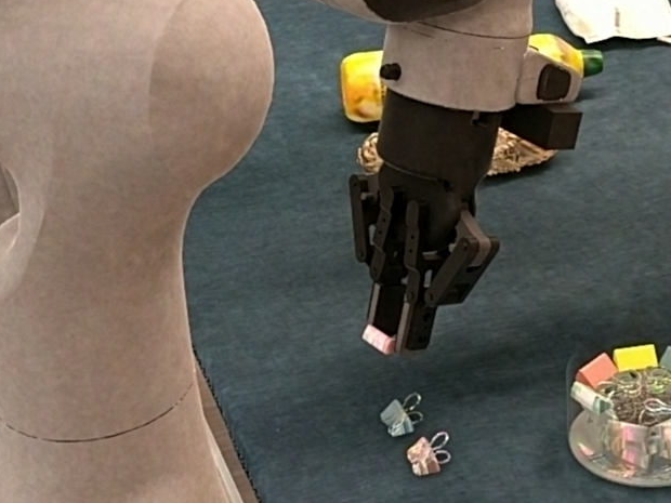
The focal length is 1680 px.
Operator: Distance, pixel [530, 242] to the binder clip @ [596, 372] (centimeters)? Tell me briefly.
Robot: About 24.3cm, straight-line.
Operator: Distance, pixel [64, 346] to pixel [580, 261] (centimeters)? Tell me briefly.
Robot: About 54.0cm, straight-line.
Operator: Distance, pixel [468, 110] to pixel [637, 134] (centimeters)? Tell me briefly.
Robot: About 44.2cm, straight-line.
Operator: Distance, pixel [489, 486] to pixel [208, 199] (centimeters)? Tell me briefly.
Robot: About 45.8cm, straight-line.
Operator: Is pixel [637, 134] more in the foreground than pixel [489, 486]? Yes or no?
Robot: No.
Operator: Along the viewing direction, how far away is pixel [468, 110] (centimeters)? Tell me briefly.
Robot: Estimated at 103.0cm.
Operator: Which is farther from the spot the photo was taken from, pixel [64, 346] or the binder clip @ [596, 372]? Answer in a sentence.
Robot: It would be the binder clip @ [596, 372].
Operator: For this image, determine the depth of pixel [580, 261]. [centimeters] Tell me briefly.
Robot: Looks like 126.2cm.
